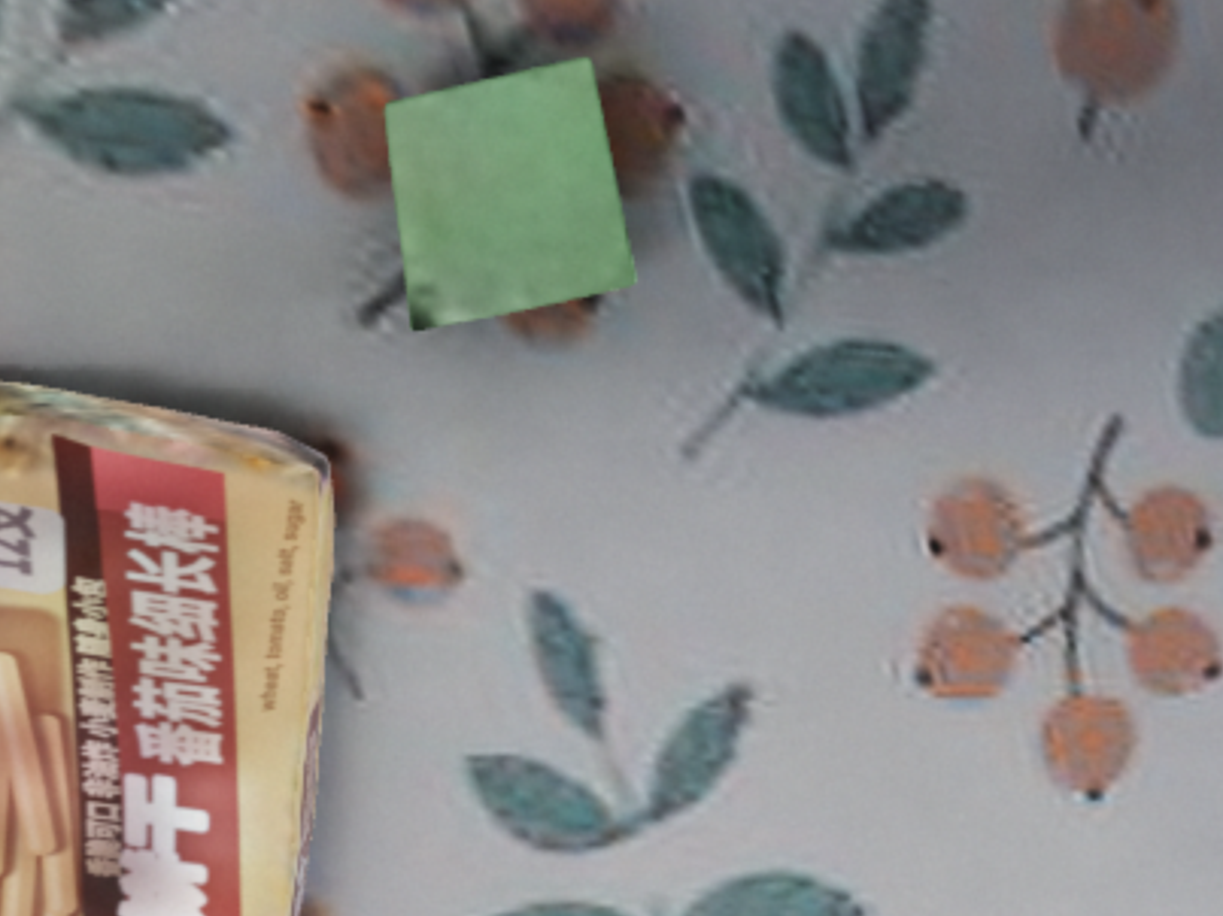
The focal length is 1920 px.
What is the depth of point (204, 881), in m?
0.355
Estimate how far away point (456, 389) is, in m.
0.352
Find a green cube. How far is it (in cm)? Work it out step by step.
Location: (535, 162)
Edge pixels: (478, 82), (525, 308)
Size in the image = √((525 - 478)² + (308 - 82)²) = 231 px
Physical size ≈ 3.6 cm
Depth = focal length × physical size / size in the image = 1920 × 3.6 / 231 = 29.9 cm
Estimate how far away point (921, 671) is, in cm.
36.8
